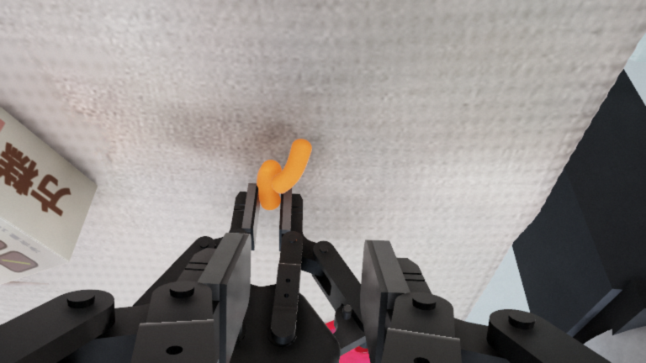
Tell me how far it is between the surface at (x=89, y=332) and the surface at (x=40, y=299).
=> about 0.444 m
At what distance from the camera does the surface at (x=40, y=299) appear?
=> about 0.486 m
What distance separates the surface at (x=577, y=13) from the camera?
=> about 0.270 m
Checking: how far is the surface at (x=89, y=332) from my camera right now?
=> about 0.101 m
I'd like to know the distance between the surface at (x=156, y=331) and the surface at (x=577, y=13).
=> about 0.261 m
depth of the surface at (x=166, y=9)
=> about 0.270 m
How far from the camera would you say the surface at (x=477, y=51) is?
=> about 0.287 m
What's the as-the-crow-flies distance from the surface at (x=452, y=133) to the surface at (x=477, y=51)?
=> about 0.059 m
